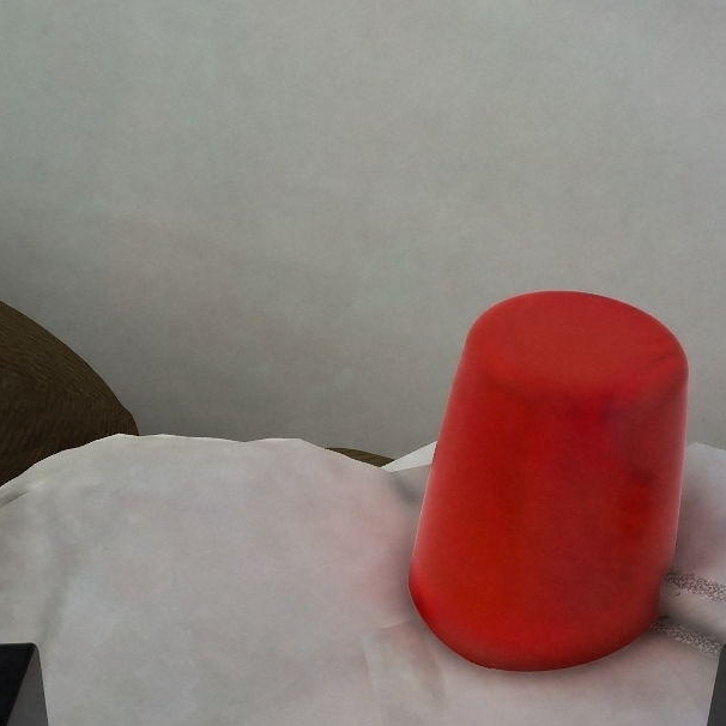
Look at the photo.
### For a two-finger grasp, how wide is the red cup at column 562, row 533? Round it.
Around 6 cm across.

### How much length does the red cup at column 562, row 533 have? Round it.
About 10 cm, I think.

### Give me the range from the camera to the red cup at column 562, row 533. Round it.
Roughly 27 cm from the viewpoint.

